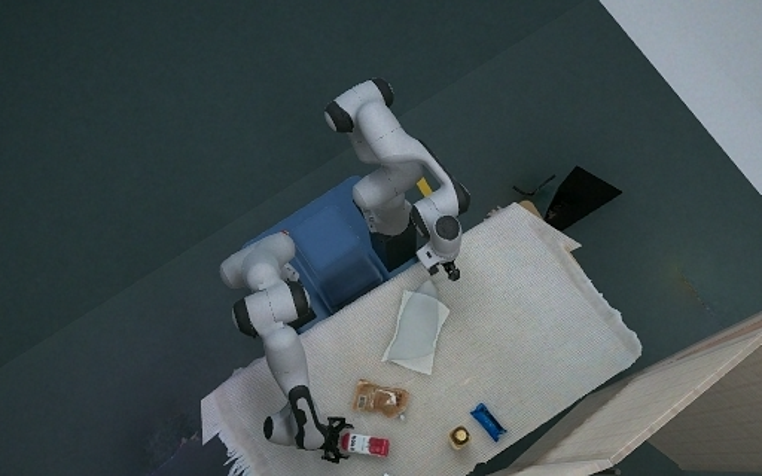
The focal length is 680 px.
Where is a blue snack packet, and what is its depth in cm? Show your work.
Location: (487, 420)
Edges: (476, 408), (499, 434)
Apparent size = √((499 − 476)² + (434 − 408)²) = 35 px
Actual size ≈ 11.4 cm
Distance from the camera = focal length × actual size ÷ apparent size = 680 × 11.4 ÷ 35 = 221.5 cm
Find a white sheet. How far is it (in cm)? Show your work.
Location: (418, 327)
Edges: (406, 367), (427, 296)
Apparent size = √((427 − 406)² + (367 − 296)²) = 74 px
Actual size ≈ 26.3 cm
Distance from the camera = focal length × actual size ÷ apparent size = 680 × 26.3 ÷ 74 = 241.7 cm
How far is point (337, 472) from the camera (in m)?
2.304
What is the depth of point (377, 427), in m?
2.347
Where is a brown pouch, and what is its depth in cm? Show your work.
Location: (386, 400)
Edges: (355, 394), (406, 406)
Apparent size = √((406 − 355)² + (406 − 394)²) = 52 px
Actual size ≈ 17.8 cm
Distance from the camera = focal length × actual size ÷ apparent size = 680 × 17.8 ÷ 52 = 232.8 cm
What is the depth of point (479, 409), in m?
2.331
